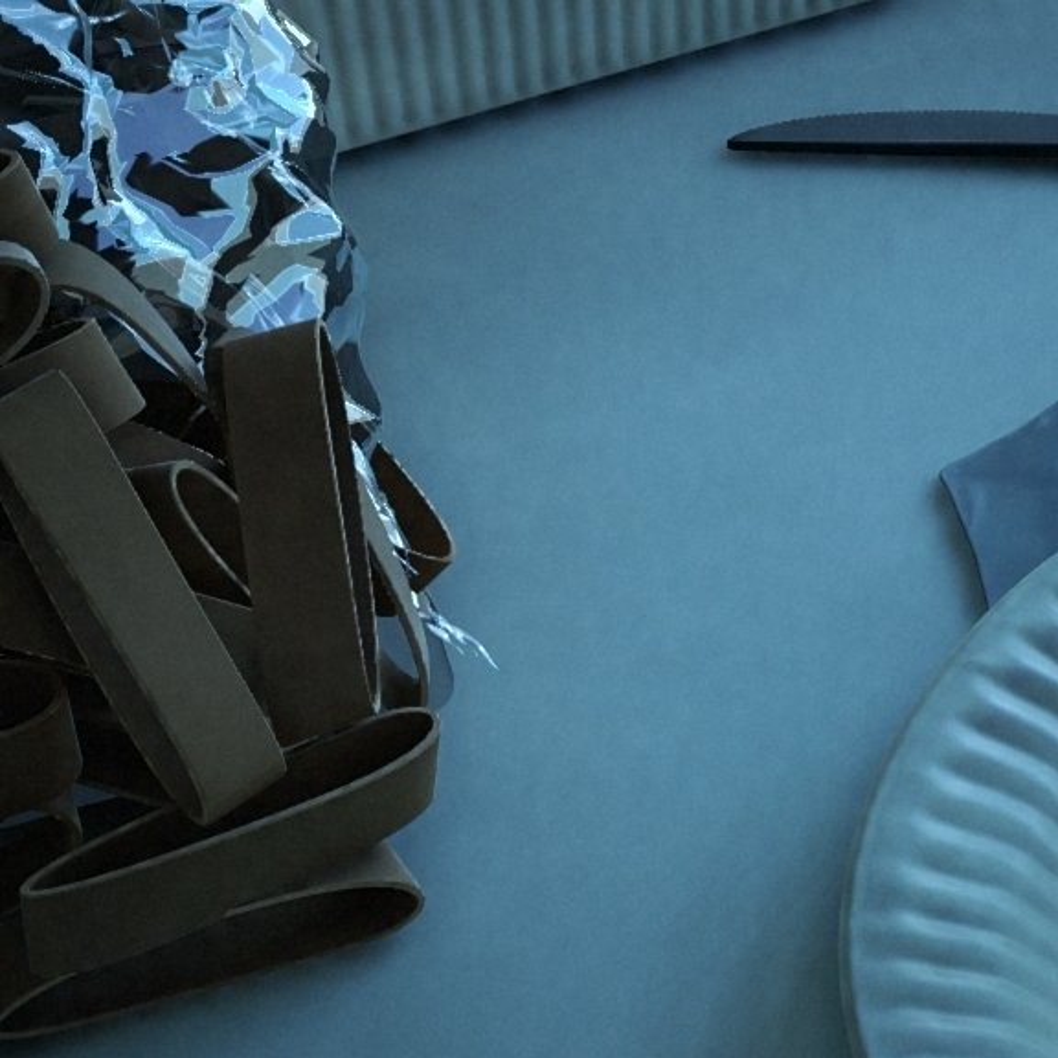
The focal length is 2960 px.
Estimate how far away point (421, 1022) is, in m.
0.36
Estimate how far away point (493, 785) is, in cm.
40.0
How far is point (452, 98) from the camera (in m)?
0.55
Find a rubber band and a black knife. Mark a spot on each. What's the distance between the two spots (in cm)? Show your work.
Rubber band: at (283, 511), depth ≈ 37.2 cm
Black knife: at (1055, 142), depth ≈ 53.1 cm
Difference in the image plane ≈ 14.1 cm
Depth difference = 53.1 − 37.2 = 15.9 cm
Straight-line distance = √(difference in the image plane² + depth difference²) = √(14.1² + 15.9²) = 21.3 cm
